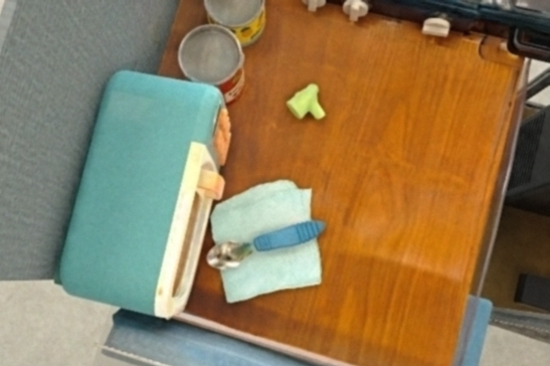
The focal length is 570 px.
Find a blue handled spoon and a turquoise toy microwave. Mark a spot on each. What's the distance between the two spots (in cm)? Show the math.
Blue handled spoon: at (225, 260), depth ~ 62.8 cm
Turquoise toy microwave: at (175, 169), depth ~ 49.7 cm
Gap across the image ~ 10.3 cm
Depth gap = 62.8 - 49.7 = 13.1 cm
Total distance = sqrt(gap across the image**2 + depth gap**2) = sqrt(10.3**2 + 13.1**2) = 16.7 cm
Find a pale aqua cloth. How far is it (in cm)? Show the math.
Position in the image: (235, 225)
Edges: (212, 229), (311, 192)
Apparent size = sqrt((311 - 212)**2 + (229 - 192)**2) = 106 px
Physical size ~ 11.9 cm
Depth = focal length * physical size / apparent size = 570 * 11.9 / 106 = 64.0 cm
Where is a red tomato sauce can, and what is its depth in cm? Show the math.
Position in the image: (196, 57)
Edges: (183, 39), (244, 78)
Apparent size = sqrt((244 - 183)**2 + (78 - 39)**2) = 72 px
Physical size ~ 7.9 cm
Depth = focal length * physical size / apparent size = 570 * 7.9 / 72 = 62.5 cm
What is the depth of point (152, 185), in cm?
49.7
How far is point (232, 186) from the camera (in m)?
0.646
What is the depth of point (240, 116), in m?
0.656
